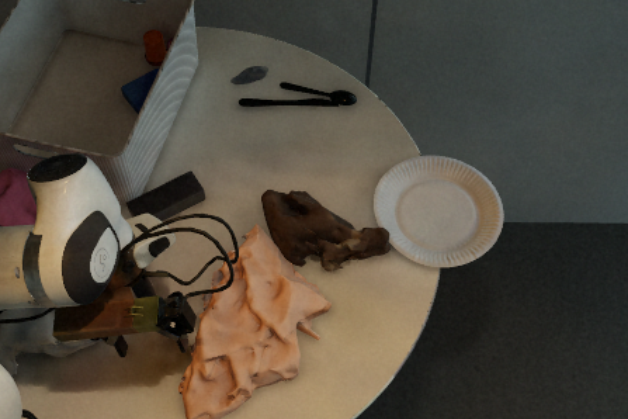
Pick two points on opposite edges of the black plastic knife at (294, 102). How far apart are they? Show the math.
Real span ≈ 17.6 cm
Edges: (238, 102), (332, 102)
Span in the image = 332 - 238 = 94 px
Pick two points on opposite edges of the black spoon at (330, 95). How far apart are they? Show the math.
Real span ≈ 13.7 cm
Edges: (285, 89), (356, 99)
Span in the image = √((356 - 285)² + (99 - 89)²) = 72 px
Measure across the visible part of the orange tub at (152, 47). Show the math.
Real span ≈ 5.9 cm
Edges: (151, 29), (157, 61)
Span in the image = √((157 - 151)² + (61 - 29)²) = 33 px
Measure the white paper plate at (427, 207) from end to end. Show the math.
Real span ≈ 22.6 cm
Edges: (373, 211), (502, 211)
Span in the image = 502 - 373 = 129 px
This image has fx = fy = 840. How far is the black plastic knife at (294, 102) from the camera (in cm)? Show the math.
Distance from the camera = focal length · real span / span in the image = 840 · 17.6 / 94 = 157.3 cm
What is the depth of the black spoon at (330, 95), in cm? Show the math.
Distance from the camera = focal length · real span / span in the image = 840 · 13.7 / 72 = 159.8 cm
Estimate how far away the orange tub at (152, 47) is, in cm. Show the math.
Distance from the camera = focal length · real span / span in the image = 840 · 5.9 / 33 = 150.2 cm
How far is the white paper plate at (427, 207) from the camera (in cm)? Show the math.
Distance from the camera = focal length · real span / span in the image = 840 · 22.6 / 129 = 147.2 cm
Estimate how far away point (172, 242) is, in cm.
110.7
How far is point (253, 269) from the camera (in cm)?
134.6
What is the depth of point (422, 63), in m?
2.116
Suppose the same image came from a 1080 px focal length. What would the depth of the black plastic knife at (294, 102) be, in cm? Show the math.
Distance from the camera = focal length · real span / span in the image = 1080 · 17.6 / 94 = 202.2 cm
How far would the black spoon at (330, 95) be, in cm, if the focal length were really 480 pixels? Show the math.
Distance from the camera = focal length · real span / span in the image = 480 · 13.7 / 72 = 91.3 cm
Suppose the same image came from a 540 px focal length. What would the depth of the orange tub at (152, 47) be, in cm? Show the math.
Distance from the camera = focal length · real span / span in the image = 540 · 5.9 / 33 = 96.5 cm
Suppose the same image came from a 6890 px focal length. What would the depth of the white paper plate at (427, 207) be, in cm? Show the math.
Distance from the camera = focal length · real span / span in the image = 6890 · 22.6 / 129 = 1207.1 cm
